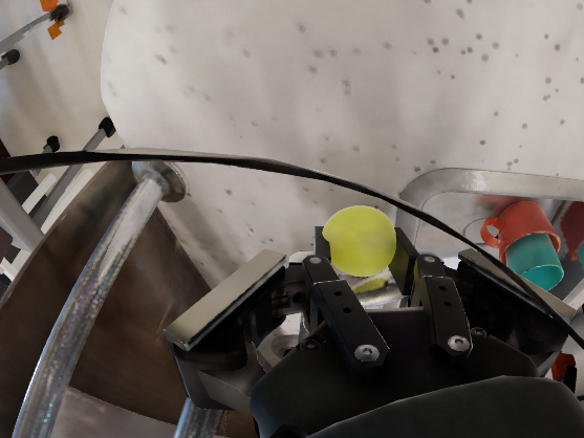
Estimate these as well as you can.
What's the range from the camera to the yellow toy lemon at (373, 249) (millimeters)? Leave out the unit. 139
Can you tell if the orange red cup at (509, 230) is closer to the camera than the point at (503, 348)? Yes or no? no
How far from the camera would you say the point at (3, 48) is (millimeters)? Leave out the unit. 451
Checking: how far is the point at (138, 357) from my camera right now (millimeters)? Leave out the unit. 208
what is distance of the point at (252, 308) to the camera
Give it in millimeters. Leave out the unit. 100
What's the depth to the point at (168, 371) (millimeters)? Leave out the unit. 244
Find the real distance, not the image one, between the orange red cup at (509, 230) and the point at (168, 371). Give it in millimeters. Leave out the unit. 318
